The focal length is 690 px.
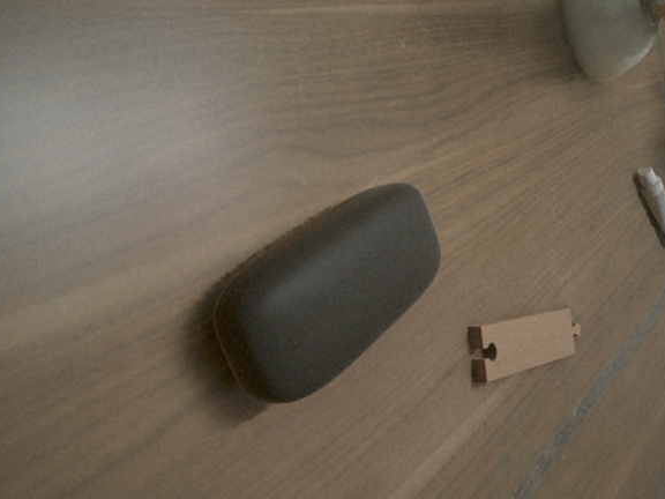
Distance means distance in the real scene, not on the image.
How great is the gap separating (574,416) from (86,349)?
45.5 cm

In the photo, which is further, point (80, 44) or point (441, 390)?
point (441, 390)

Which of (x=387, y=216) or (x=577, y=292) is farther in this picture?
(x=577, y=292)

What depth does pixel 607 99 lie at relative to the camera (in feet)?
2.439

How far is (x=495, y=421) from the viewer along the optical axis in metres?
0.495

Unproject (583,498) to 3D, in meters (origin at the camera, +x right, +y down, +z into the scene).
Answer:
(0.215, 0.213, 0.588)

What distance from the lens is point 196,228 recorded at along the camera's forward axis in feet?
1.046

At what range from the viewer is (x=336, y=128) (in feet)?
1.315

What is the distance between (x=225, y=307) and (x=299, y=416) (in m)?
0.087

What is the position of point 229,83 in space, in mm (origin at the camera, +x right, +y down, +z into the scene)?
(-51, -83, 344)

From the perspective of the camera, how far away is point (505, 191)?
0.546 meters

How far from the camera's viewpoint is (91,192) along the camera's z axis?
0.282m

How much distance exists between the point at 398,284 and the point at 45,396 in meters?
0.176

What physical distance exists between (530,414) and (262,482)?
0.278m

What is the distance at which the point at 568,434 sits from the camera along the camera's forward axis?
0.580 metres

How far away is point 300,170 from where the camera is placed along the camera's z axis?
0.375 meters
